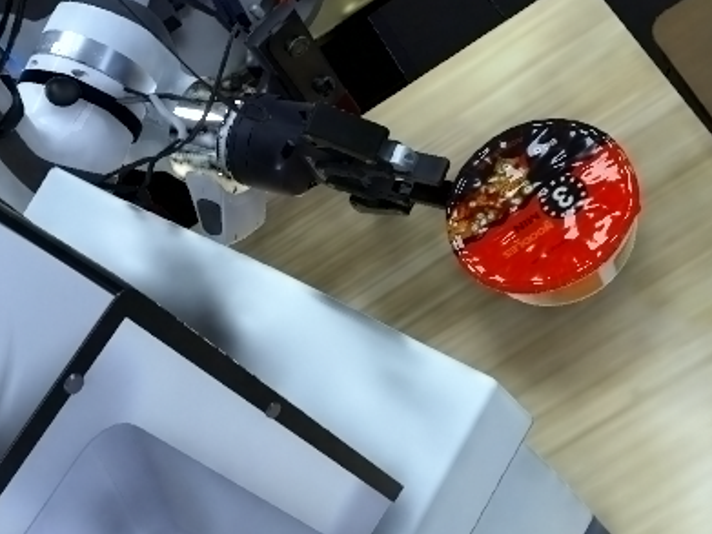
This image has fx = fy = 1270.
Say the depth of the instant noodle bowl at (532, 190).
Answer:
Approximately 36.4 inches.
Looking at this photo, what's the depth of the spot at (547, 431)?
Answer:
Approximately 36.3 inches.
how far apart the spot at (248, 303) and the spot at (141, 365)
Answer:
Approximately 10.3 inches.
Tell me how far into the scene the spot at (141, 365) sits, measured from the camera.
Answer:
Approximately 16.3 inches.
need distance the instant noodle bowl at (532, 190) to the spot at (579, 46)
Answer:
Approximately 7.5 inches.
How far is the spot at (301, 139) from where the picture was taken?
Answer:
Approximately 37.6 inches.
